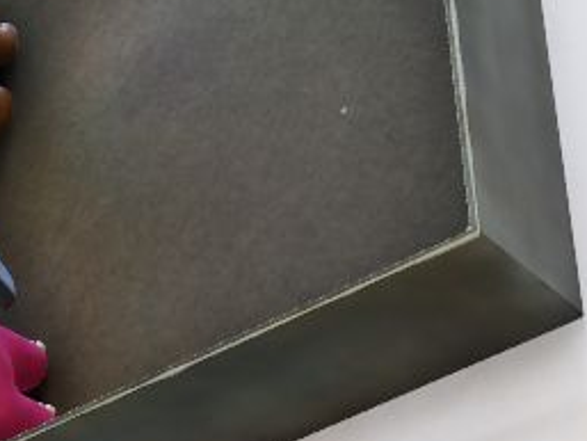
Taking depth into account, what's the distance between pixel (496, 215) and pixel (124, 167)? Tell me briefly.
Looks like 4.9 inches.

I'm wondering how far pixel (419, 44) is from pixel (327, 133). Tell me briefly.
Just about 1.0 inches.

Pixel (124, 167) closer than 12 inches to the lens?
No

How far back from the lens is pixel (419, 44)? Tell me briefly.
24.7 inches from the camera.

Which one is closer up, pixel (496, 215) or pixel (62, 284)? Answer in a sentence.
Pixel (496, 215) is nearer.

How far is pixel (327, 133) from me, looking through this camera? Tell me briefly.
Approximately 24.8 inches.

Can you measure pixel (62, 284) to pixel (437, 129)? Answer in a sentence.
I get 3.6 inches.

